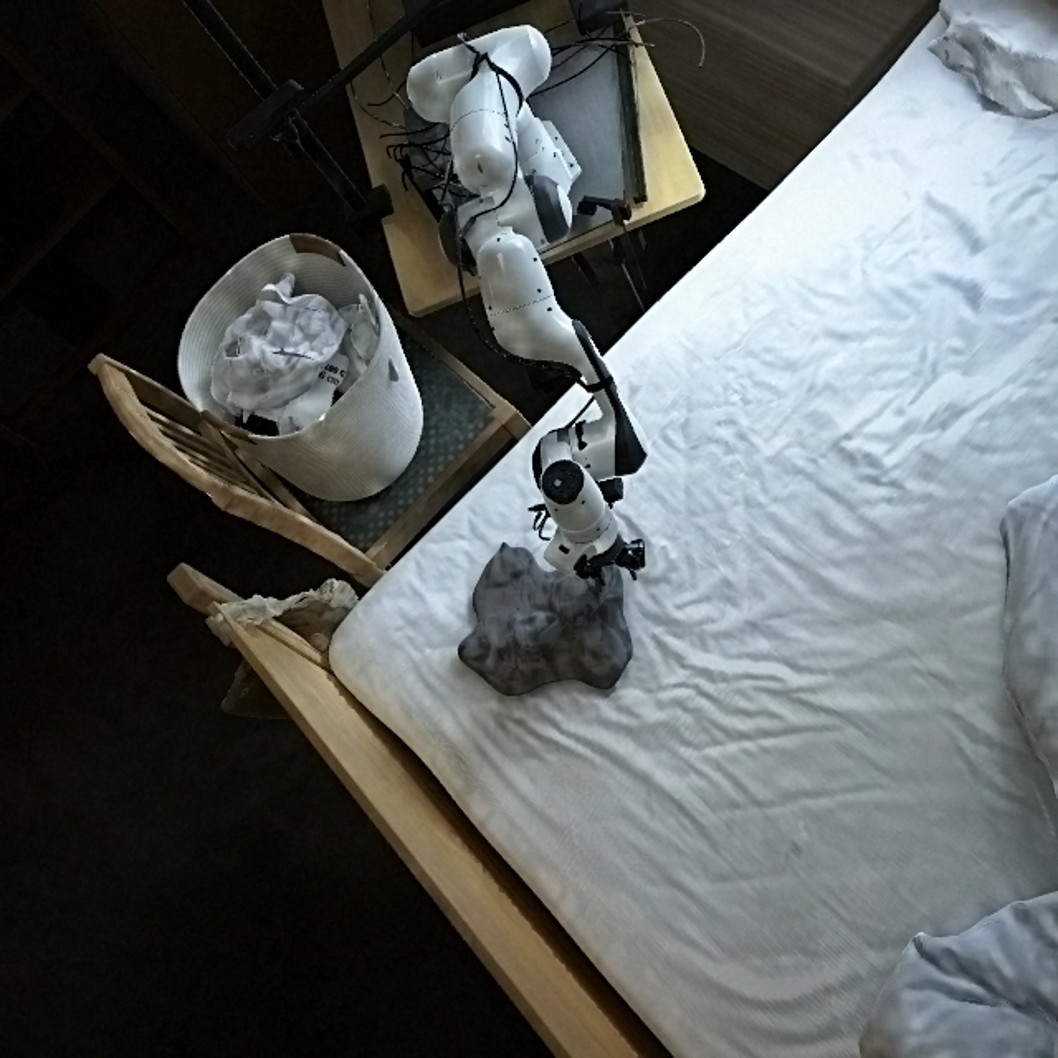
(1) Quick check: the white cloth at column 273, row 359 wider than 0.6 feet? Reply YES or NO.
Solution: YES
